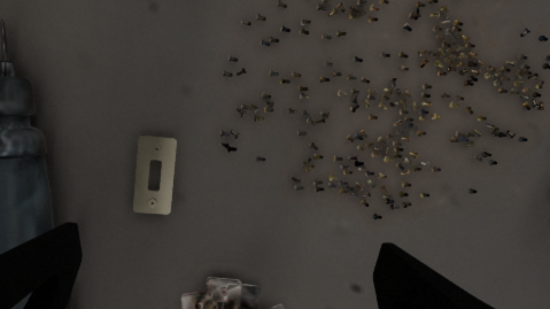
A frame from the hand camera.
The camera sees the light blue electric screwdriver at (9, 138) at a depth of 18 cm.
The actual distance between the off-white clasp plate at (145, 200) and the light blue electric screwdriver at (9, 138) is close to 8 cm.
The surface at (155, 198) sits 23 cm from the camera.
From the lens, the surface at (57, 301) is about 10 cm away.
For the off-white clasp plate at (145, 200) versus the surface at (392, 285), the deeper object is the off-white clasp plate at (145, 200).
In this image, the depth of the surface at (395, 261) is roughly 11 cm.
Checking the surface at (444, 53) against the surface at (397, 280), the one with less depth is the surface at (397, 280).
